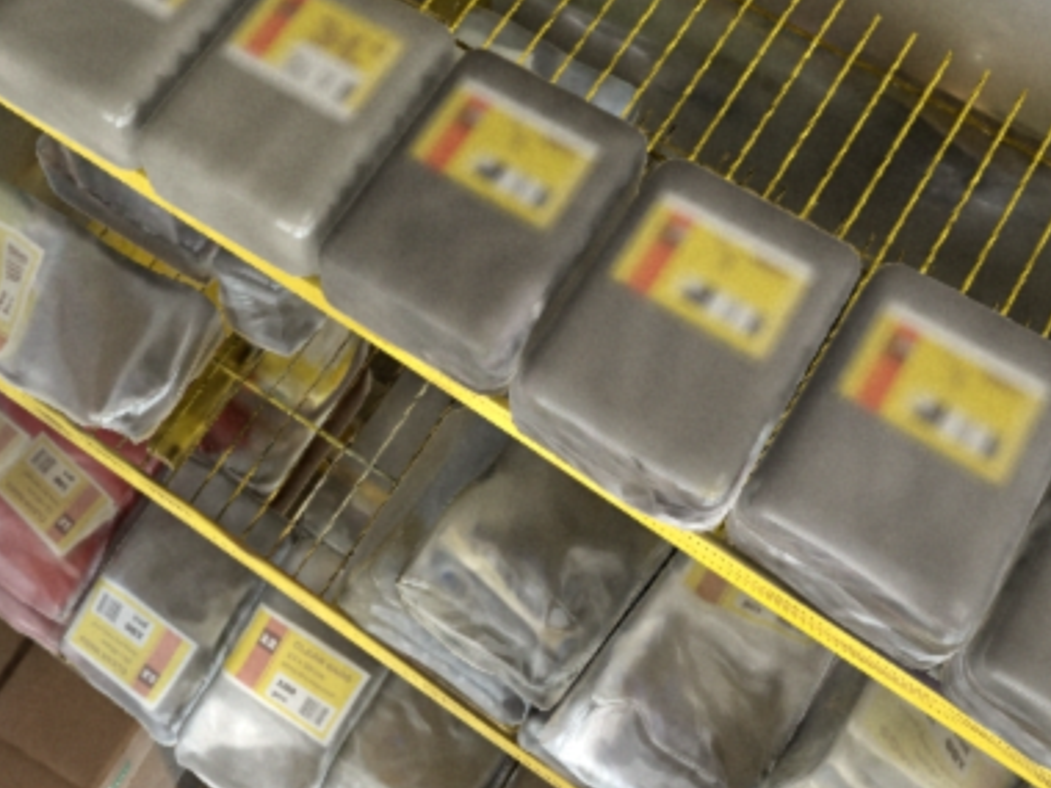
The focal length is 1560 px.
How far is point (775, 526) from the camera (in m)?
0.80
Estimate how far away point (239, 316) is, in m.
1.17
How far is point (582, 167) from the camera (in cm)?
88.8
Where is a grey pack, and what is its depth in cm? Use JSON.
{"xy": [980, 394], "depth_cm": 81.6}
